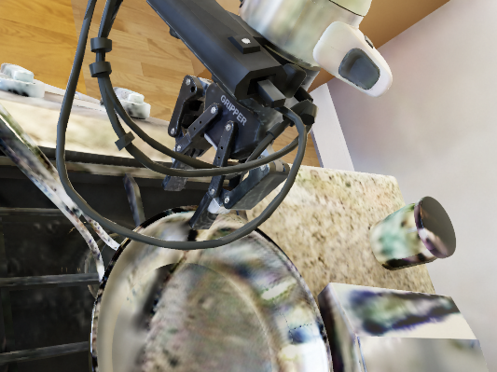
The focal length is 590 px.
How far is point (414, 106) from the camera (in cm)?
220.6
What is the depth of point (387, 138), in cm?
228.5
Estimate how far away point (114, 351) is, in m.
0.488
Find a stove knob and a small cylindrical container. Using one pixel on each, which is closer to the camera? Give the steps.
Stove knob: at (6, 76), depth: about 55.8 cm
Small cylindrical container: at (428, 237), depth: about 79.7 cm
Comparison: 55.8 < 79.7
Answer: stove knob
